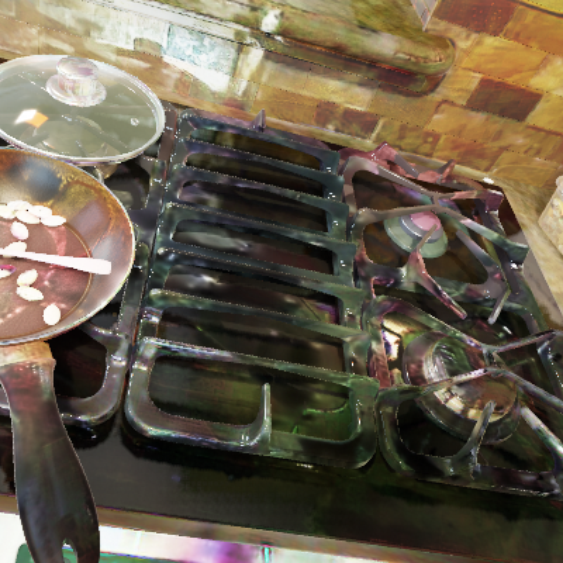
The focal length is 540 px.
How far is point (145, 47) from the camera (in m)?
0.734
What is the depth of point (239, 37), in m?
0.708
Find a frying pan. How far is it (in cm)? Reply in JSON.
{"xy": [47, 487], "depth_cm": 27.9}
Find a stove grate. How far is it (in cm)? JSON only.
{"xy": [144, 352], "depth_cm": 42.8}
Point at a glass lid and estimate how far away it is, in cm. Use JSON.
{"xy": [127, 123], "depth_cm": 56.0}
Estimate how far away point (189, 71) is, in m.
0.756
